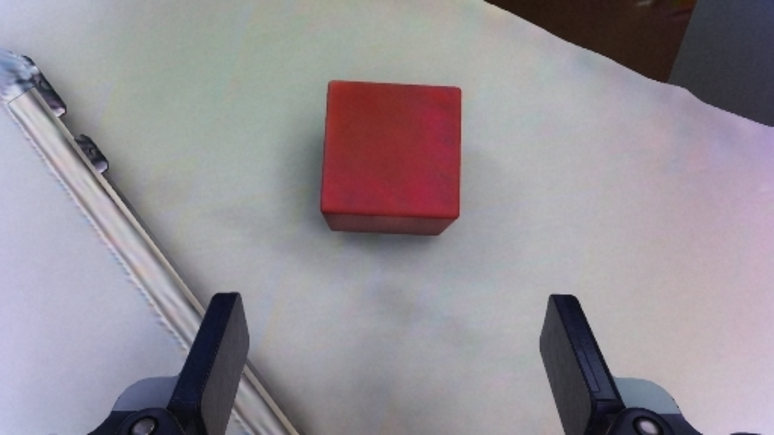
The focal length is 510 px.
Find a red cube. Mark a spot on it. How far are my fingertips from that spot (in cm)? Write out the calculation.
Where the fingertips would meet: at (392, 288), depth ≈ 15.7 cm
Red cube: at (374, 126), depth ≈ 18.6 cm
Ahead = object depth - fingertip depth = 18.6 - 15.7 = 2.9 cm
Right of the fingertips ≈ -0.6 cm
Down from the fingertips ≈ -5.5 cm
Distance = √(ahead² + right² + down²) = √(2.9² + (-0.6)² + (-5.5)²) = 6.2 cm
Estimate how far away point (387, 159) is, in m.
0.18
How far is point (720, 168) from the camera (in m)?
0.24
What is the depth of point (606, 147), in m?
0.24
